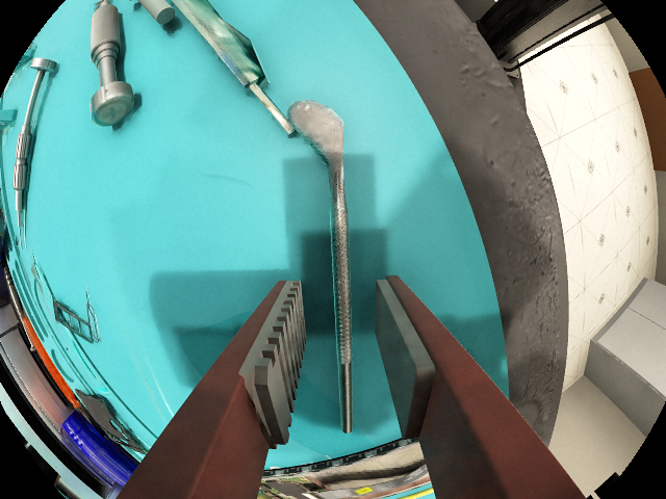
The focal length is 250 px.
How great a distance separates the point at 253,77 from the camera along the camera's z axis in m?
0.060

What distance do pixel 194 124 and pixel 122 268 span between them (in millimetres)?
69

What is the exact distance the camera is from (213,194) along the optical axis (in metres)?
0.076

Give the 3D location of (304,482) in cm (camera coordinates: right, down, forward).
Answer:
(-1.8, 14.8, 11.1)

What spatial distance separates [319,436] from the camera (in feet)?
0.336

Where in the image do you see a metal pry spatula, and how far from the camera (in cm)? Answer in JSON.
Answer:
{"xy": [322, 140], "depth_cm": 7.0}

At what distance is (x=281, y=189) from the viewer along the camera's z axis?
7.6cm

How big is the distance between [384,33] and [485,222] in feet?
0.258

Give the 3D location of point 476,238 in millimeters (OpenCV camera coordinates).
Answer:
(50, -4, 79)

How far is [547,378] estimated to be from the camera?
0.102 meters

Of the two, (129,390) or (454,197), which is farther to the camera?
(129,390)

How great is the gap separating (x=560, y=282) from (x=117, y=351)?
0.234 m

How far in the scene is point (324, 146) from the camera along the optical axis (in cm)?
7.0

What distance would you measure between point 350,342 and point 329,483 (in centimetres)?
12.6

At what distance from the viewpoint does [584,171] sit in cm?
83.9

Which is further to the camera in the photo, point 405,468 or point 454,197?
point 405,468

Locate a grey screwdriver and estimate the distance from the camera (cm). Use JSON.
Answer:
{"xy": [114, 95], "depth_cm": 5.3}

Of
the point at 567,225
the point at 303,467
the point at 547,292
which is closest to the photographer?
the point at 547,292

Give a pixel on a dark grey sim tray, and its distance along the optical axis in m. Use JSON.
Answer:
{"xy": [57, 304], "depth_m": 0.086}

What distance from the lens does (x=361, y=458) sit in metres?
0.101
